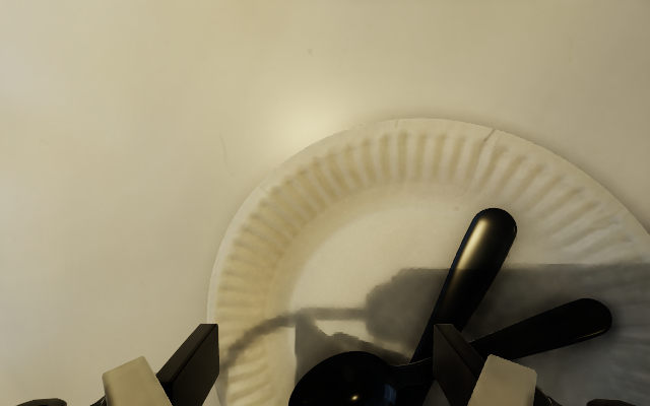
### how far up or down should you move the gripper, in its own frame, to line up on point (223, 198), in cm?
Jog 5.5 centimeters up.

### In gripper coordinates, how is point (609, 63) offset from the fingertips, in cm?
It's 13.5 centimeters to the right, 12.2 centimeters up and 1.9 centimeters forward.

### Is point (346, 302) at a distance of less than 2.3 centimeters from the tips of the gripper fingers? (yes/no)
No.

### Which way to point (223, 198) from the tool tip, left or right?
Left!

### What is the projected distance from the fingertips to point (223, 198) along the approach direction, in cm?
6.2 centimeters ahead.

